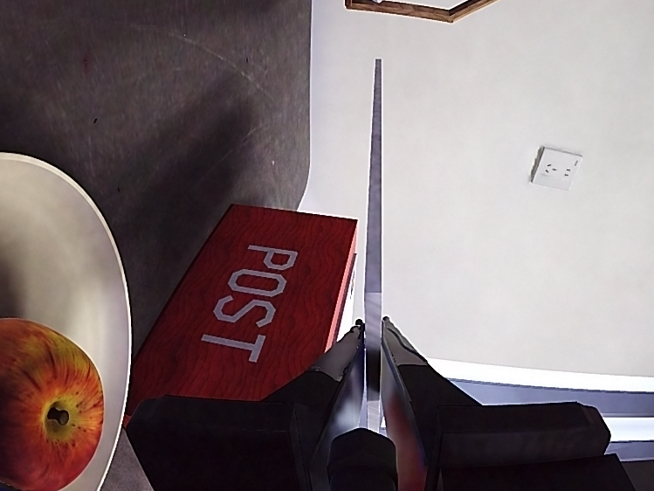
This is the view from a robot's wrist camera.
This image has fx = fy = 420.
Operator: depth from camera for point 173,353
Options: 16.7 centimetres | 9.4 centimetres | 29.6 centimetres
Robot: 29.6 centimetres
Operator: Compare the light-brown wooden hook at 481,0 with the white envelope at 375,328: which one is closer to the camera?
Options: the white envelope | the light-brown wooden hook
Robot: the white envelope
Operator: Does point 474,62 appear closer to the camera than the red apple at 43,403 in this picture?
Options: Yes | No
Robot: No
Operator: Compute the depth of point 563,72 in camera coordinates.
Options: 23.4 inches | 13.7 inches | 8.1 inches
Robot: 23.4 inches
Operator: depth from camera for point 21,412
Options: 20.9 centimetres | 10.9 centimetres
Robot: 10.9 centimetres
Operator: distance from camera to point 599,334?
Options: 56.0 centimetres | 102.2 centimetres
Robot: 102.2 centimetres
